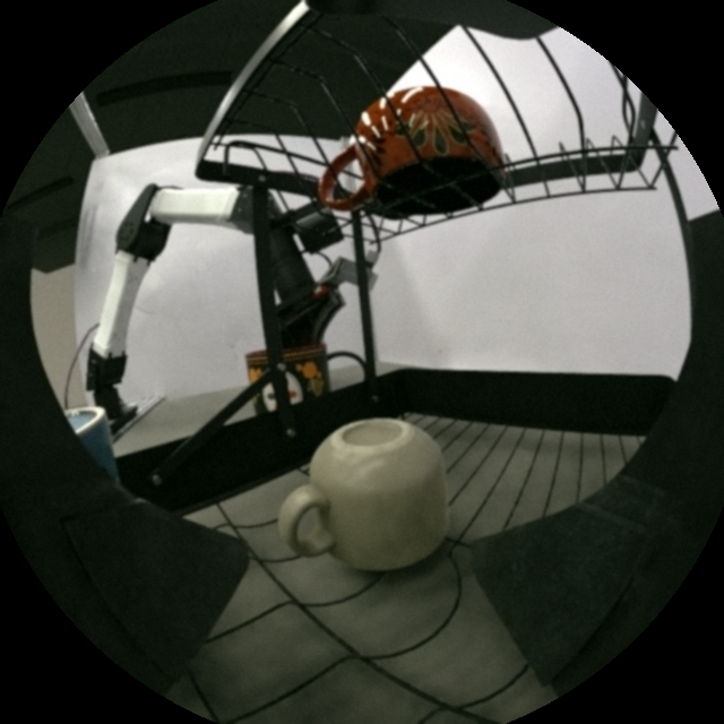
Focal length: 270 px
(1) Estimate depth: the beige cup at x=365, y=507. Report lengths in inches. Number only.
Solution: 3.5
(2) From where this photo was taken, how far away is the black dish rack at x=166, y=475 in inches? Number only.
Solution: 4.9
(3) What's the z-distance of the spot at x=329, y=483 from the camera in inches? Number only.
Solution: 3.8
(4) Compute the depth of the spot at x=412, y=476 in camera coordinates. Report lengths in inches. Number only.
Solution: 3.6
